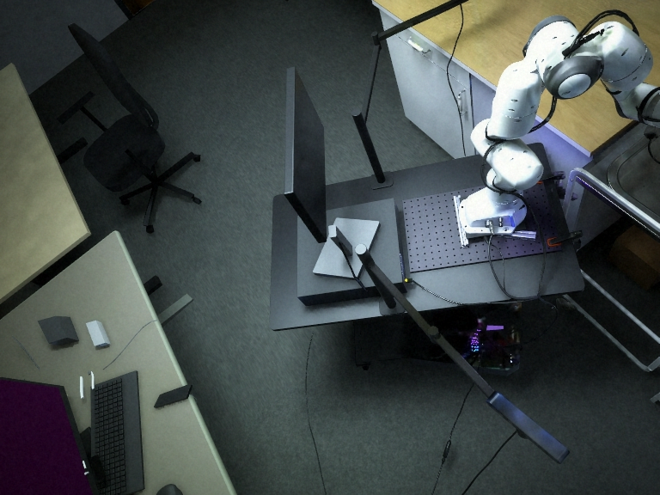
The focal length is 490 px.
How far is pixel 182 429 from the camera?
5.818 ft

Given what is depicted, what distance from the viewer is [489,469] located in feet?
6.781

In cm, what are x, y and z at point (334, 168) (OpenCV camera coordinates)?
(2.9, -48.7, 301.3)

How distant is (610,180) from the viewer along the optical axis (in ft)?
4.945

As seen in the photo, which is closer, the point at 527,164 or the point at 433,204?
the point at 527,164

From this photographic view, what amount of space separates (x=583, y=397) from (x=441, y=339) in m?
1.279

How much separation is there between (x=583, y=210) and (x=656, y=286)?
589 mm

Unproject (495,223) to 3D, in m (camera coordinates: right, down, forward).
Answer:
(0.560, -0.083, 1.648)

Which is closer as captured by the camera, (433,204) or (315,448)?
(433,204)

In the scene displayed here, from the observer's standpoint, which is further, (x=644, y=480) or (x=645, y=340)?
(x=645, y=340)

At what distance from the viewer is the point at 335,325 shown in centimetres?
256.0

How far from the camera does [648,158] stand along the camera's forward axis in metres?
1.619

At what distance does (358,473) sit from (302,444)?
0.303 metres

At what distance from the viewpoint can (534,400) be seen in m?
2.130

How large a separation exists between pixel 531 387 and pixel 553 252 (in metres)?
0.819

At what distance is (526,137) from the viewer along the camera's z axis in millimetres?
1887

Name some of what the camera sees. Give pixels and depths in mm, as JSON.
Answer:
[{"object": "desktop monitor", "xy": [300, 188], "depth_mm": 1373}, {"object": "flat black block", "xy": [179, 393], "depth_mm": 1825}]

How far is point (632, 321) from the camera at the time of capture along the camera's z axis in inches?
84.67
